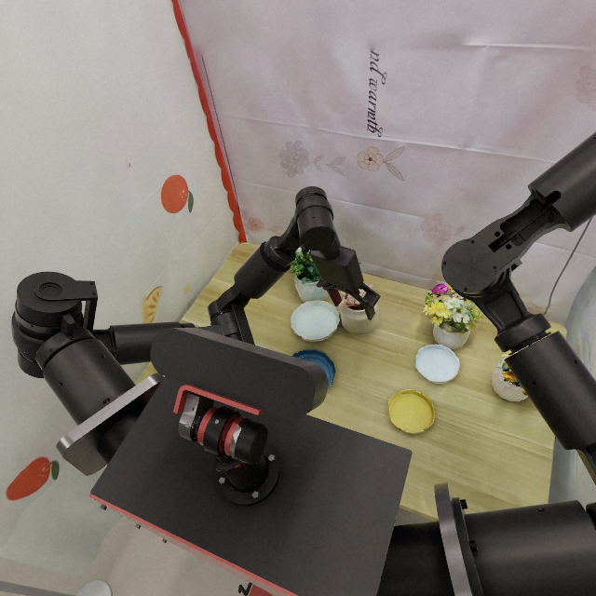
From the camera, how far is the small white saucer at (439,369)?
Looks like 1104 mm.
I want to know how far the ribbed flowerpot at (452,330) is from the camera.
Roughly 1101 mm.
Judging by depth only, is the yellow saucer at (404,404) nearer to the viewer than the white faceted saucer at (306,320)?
Yes
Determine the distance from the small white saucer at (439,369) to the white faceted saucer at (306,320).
Estimated: 379 mm.
